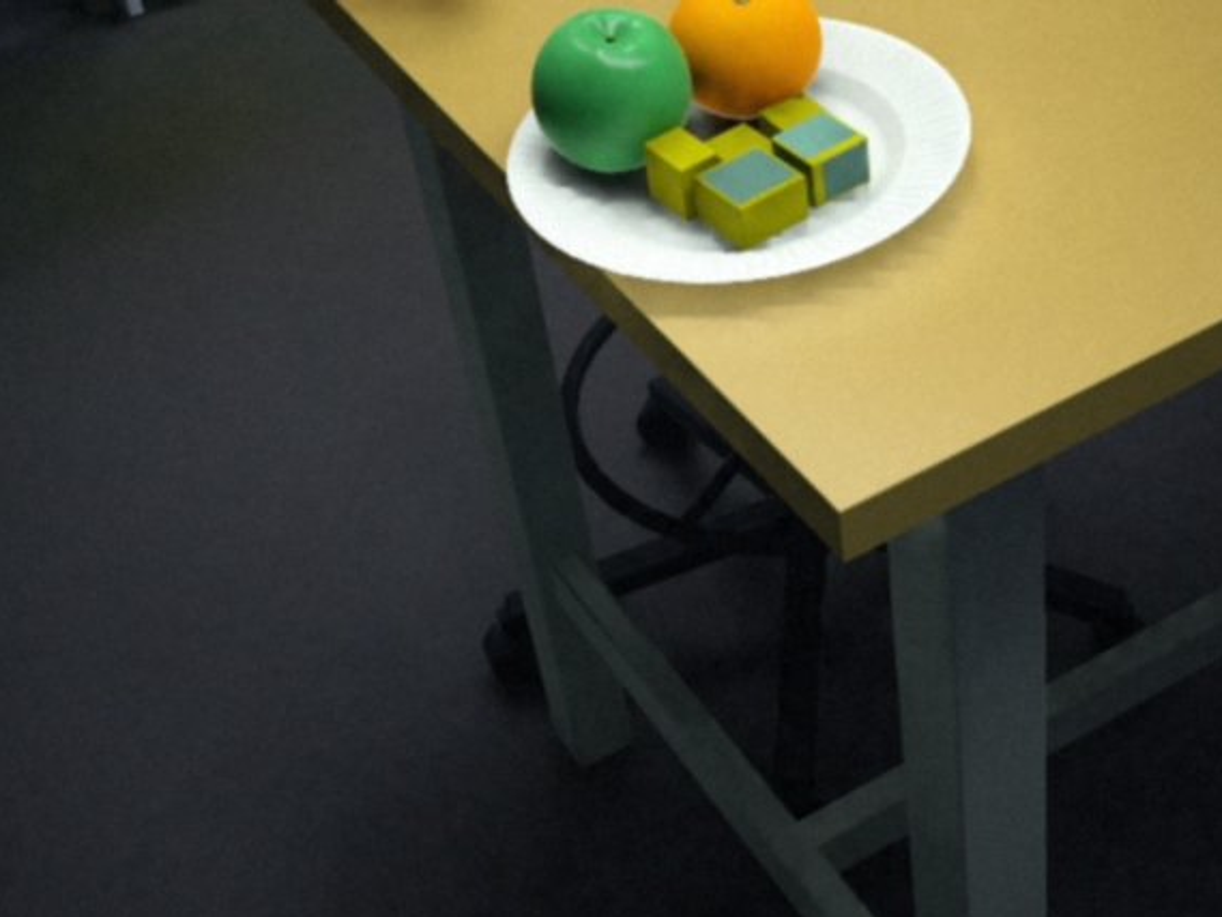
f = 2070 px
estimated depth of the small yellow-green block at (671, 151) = 97.6 centimeters.
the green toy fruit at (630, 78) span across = 7.7 centimeters.
